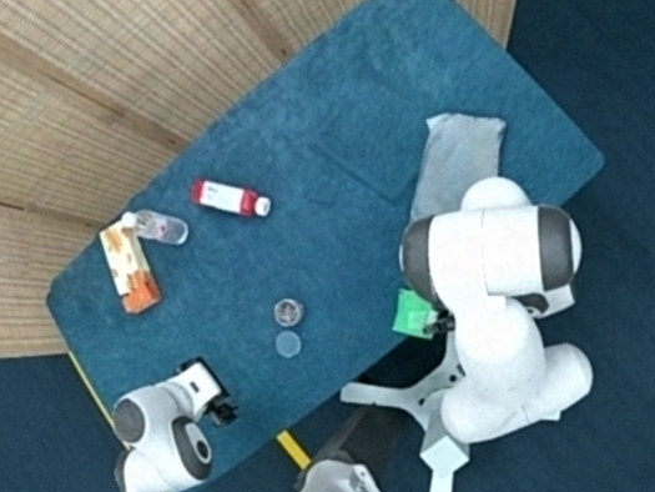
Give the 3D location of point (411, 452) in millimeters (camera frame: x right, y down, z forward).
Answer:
(287, 784, 1907)

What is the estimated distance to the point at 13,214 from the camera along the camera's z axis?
1593 millimetres

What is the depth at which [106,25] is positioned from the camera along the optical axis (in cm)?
125.1

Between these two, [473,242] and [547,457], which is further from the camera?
[547,457]

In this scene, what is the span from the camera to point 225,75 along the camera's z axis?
1.79m

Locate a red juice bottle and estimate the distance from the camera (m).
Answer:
[220, 192], 1.280 m

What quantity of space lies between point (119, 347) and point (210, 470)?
69.1 cm

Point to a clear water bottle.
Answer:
(160, 230)

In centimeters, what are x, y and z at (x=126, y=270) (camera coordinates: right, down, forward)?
(-52.5, 7.5, 134.1)

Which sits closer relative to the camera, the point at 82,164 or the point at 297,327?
the point at 297,327

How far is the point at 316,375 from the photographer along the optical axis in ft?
4.11

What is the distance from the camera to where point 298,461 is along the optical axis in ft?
6.59

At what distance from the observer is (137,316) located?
1.38 m

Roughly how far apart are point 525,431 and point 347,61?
1.43 m

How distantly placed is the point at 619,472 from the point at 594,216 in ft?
3.29

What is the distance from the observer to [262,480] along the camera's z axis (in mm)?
2043

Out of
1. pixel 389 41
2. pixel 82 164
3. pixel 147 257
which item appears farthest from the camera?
pixel 82 164

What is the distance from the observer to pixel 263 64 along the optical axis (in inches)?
73.42

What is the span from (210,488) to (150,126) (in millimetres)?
1464
